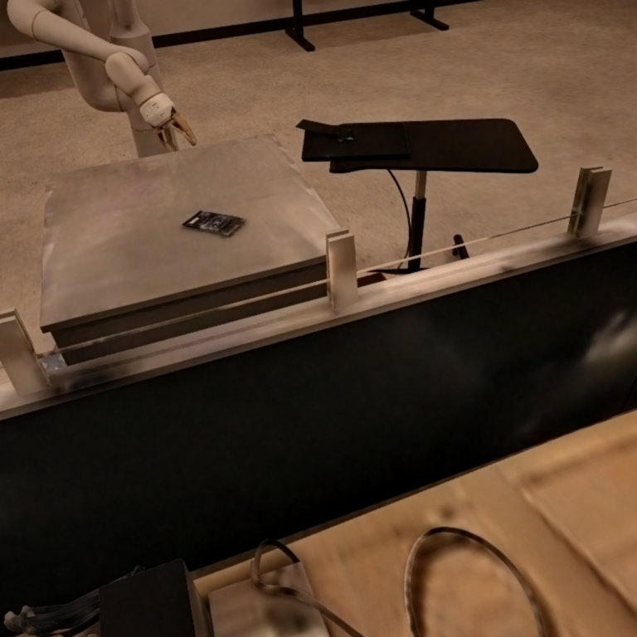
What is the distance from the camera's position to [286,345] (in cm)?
106.0

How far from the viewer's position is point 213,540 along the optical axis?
1.389 m

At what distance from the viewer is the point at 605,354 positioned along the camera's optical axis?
4.922 ft

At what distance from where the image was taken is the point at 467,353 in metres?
1.279

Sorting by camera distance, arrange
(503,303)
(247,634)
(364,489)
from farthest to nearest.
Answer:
(364,489)
(503,303)
(247,634)

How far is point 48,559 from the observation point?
1207mm

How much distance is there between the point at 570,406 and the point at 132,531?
1.209 metres

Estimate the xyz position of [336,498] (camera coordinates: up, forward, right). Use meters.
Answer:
(-0.468, 1.470, 0.046)

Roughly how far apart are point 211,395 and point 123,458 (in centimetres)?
21.5

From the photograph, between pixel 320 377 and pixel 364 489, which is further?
pixel 364 489

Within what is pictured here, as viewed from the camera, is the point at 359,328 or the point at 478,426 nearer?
the point at 359,328

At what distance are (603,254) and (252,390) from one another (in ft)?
2.655

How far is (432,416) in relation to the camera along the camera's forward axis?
139.1 cm

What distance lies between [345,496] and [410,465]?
0.630ft

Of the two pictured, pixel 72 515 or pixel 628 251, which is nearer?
pixel 72 515

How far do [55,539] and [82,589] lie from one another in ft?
0.746

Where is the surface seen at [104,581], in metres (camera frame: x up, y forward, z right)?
(-0.620, 1.332, -0.505)

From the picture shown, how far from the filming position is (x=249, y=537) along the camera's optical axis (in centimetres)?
144.1

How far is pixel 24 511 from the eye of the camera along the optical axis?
1.089 m

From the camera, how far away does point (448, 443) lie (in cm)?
149.8

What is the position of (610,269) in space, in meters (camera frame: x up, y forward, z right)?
(0.111, 1.271, 0.659)

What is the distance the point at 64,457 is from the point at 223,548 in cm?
55.9

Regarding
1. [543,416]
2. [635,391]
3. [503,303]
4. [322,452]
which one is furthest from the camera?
[635,391]
